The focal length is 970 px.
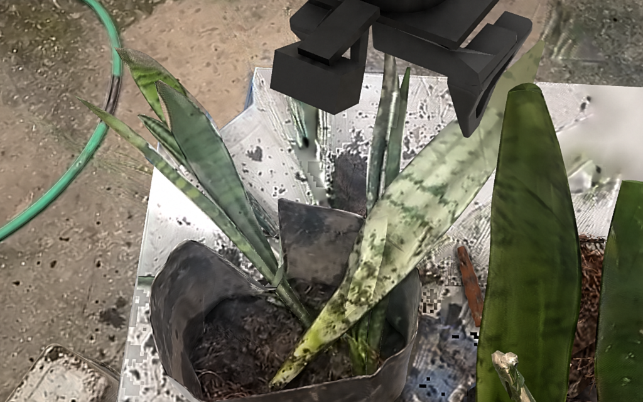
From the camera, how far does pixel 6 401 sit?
53.44 inches

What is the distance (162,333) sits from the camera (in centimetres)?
74.1

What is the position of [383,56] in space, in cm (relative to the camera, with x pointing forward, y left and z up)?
(166.9, -10.6, 24.7)

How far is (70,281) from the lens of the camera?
1.532 m

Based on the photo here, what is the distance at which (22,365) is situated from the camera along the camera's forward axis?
148.5 centimetres

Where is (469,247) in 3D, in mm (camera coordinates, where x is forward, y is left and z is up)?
(920, -140, -44)

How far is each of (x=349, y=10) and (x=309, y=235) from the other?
30.7cm

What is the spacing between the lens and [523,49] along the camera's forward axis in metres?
1.668

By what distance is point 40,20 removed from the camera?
5.599 feet

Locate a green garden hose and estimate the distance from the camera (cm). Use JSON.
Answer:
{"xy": [36, 209], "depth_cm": 156.1}

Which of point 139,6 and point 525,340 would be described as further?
point 139,6

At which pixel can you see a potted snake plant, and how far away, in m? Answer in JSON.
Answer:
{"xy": [529, 161], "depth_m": 0.361}

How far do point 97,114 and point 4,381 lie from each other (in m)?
0.760

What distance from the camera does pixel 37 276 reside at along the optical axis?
153.6 cm

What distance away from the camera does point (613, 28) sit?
168.0 cm

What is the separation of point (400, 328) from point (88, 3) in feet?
3.514

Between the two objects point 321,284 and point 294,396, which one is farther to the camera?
point 321,284

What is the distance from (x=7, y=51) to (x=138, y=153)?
0.312 metres

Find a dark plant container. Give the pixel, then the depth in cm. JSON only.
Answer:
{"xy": [214, 322], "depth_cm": 85.5}

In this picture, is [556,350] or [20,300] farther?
[20,300]
